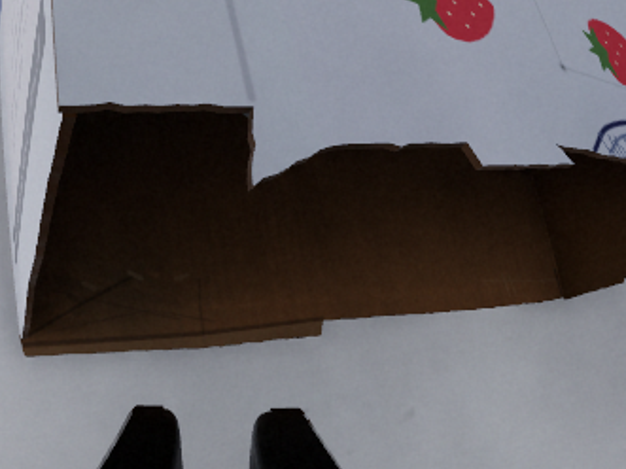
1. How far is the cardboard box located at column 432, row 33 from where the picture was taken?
0.109 m.
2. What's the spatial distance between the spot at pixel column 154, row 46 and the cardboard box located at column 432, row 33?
0.047 m.
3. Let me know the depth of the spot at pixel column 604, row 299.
0.310 m.
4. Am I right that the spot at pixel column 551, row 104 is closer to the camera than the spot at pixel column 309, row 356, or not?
Yes.
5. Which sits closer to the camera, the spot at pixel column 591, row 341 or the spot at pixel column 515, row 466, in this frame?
The spot at pixel column 515, row 466.
